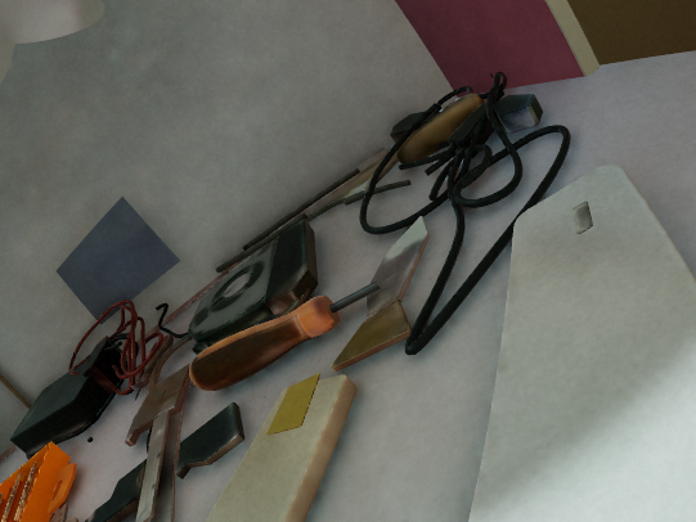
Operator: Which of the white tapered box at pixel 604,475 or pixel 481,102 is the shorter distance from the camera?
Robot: white tapered box at pixel 604,475
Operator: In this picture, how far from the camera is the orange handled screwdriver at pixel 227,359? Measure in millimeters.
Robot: 236
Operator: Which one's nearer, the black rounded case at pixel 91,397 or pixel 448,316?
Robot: pixel 448,316
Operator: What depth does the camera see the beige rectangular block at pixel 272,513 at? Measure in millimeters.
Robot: 143
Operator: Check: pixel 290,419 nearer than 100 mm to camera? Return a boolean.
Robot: False
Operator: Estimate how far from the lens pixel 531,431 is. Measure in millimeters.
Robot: 100
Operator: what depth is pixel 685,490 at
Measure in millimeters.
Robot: 66
